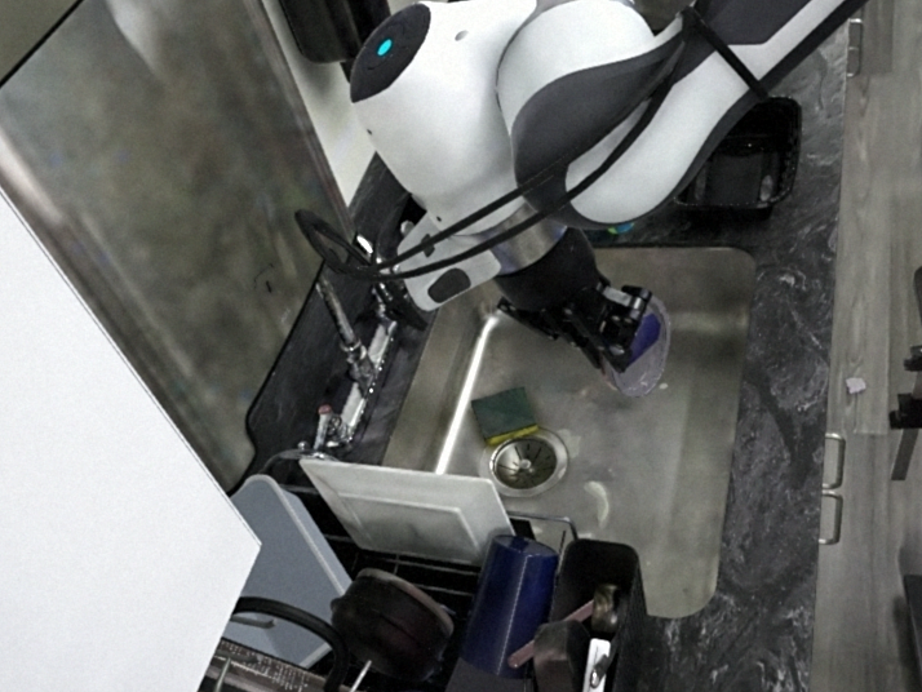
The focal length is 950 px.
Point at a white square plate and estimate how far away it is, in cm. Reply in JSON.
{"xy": [402, 505], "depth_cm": 84.0}
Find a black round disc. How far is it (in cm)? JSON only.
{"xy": [399, 617], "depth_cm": 76.2}
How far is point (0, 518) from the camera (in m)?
0.373
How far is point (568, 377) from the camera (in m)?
1.334
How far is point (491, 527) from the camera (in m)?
0.842
